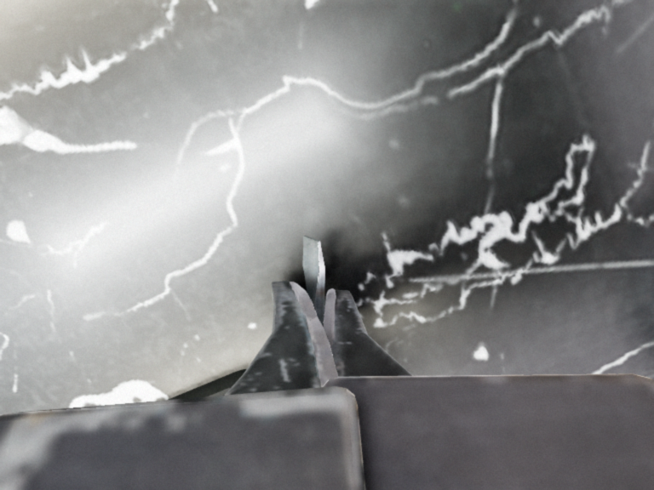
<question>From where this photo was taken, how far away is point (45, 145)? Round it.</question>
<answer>~14 cm.</answer>
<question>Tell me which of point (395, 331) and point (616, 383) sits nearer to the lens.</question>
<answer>Point (616, 383).</answer>
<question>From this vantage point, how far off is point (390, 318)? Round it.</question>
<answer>~16 cm.</answer>
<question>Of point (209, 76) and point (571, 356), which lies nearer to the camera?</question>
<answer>Point (209, 76).</answer>
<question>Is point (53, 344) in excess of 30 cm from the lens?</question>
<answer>Nope.</answer>
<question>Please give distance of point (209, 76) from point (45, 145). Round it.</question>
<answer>~4 cm.</answer>
